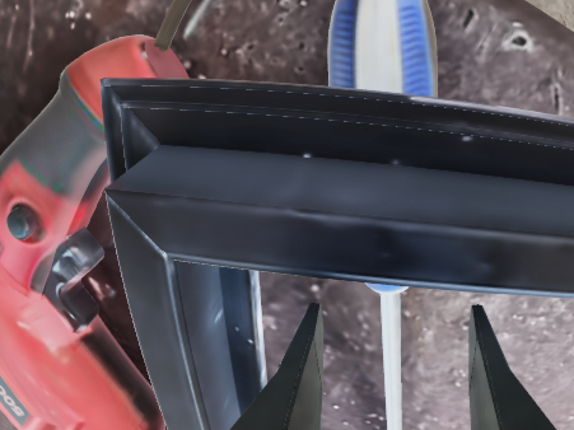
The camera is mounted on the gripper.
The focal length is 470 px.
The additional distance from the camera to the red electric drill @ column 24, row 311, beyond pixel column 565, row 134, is 6.6 cm.
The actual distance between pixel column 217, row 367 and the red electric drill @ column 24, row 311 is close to 9.3 cm.
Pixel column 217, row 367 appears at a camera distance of 16.0 cm.
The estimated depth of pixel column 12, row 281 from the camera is 17.9 cm.
